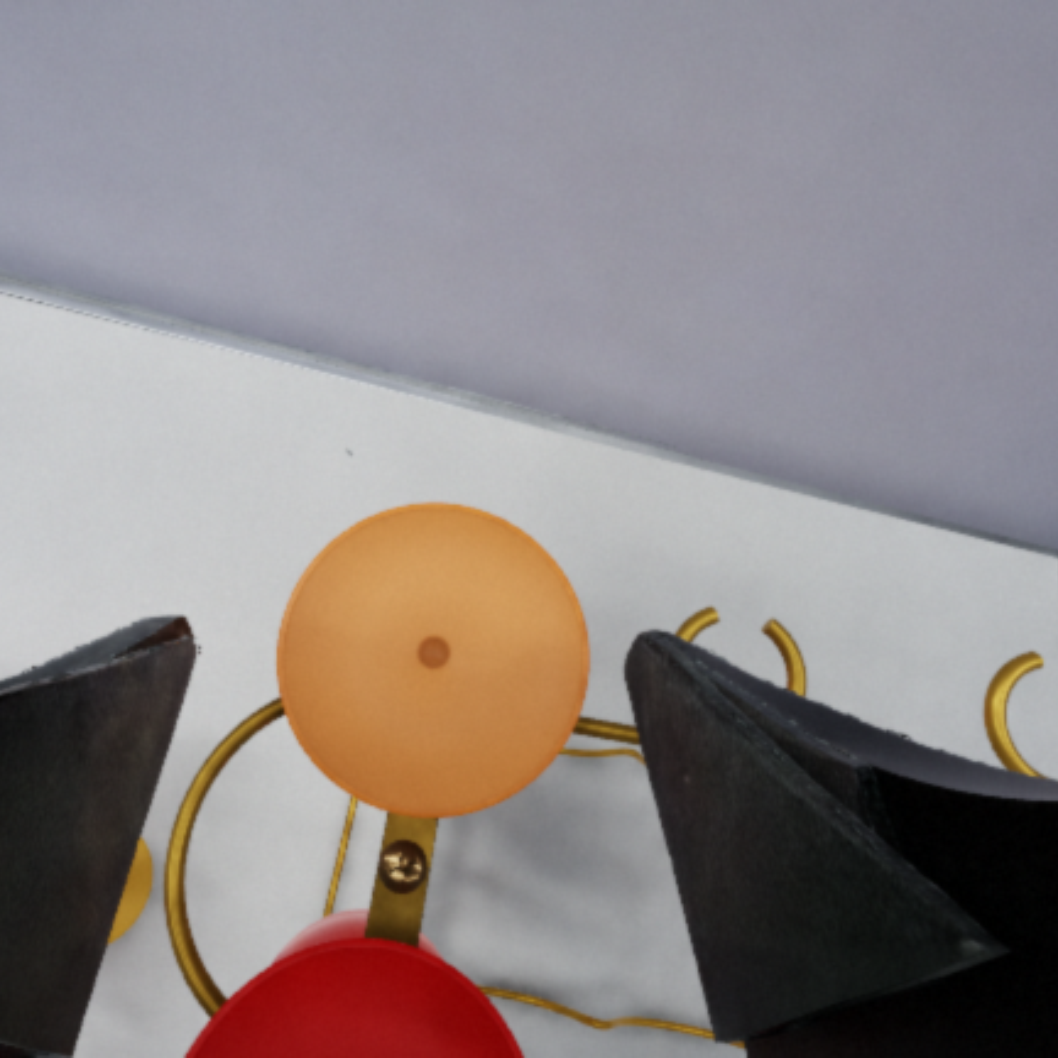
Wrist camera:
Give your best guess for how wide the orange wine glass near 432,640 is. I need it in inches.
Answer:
3.0 inches.
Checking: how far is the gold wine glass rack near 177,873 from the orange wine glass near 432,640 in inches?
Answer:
3.0 inches.
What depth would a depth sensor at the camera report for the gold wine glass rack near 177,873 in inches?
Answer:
6.2 inches.
